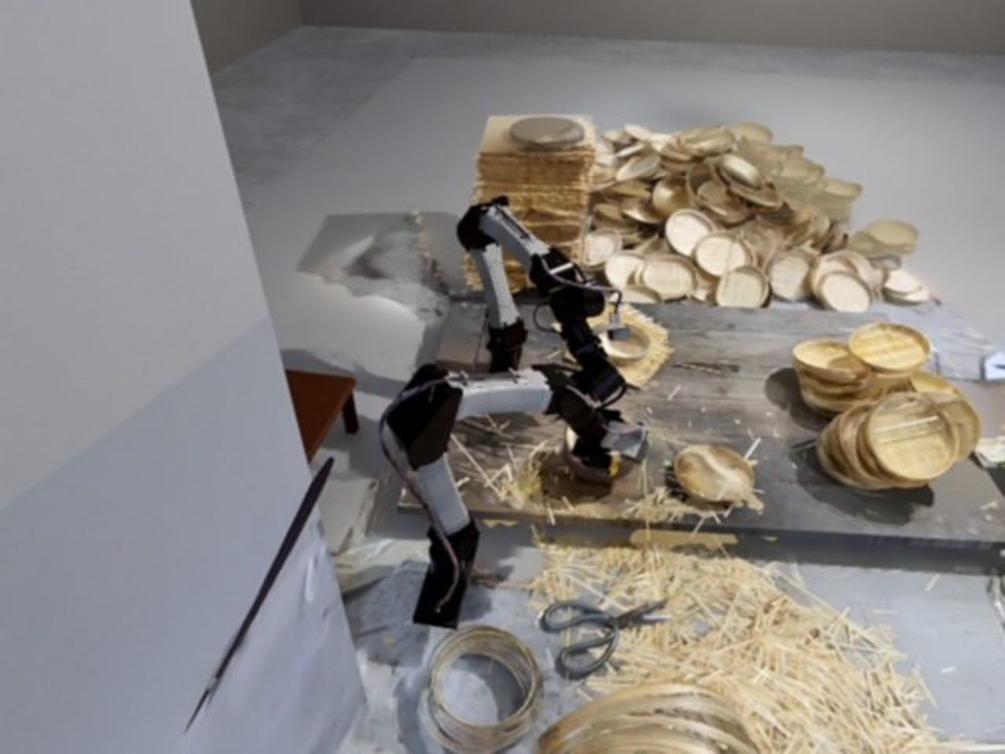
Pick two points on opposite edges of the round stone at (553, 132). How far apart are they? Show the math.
True size ~ 20.1 cm
Endpoints: (510, 132), (583, 132)
Size in the image = 583 - 510 = 73 px
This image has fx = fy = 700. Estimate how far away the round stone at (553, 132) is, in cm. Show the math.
Distance = focal length * true size / size in the image = 700 * 20.1 / 73 = 192.7 cm
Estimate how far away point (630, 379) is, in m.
1.738
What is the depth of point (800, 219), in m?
2.428
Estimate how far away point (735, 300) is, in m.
2.111
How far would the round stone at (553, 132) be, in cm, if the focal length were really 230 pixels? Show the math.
Distance = focal length * true size / size in the image = 230 * 20.1 / 73 = 63.3 cm
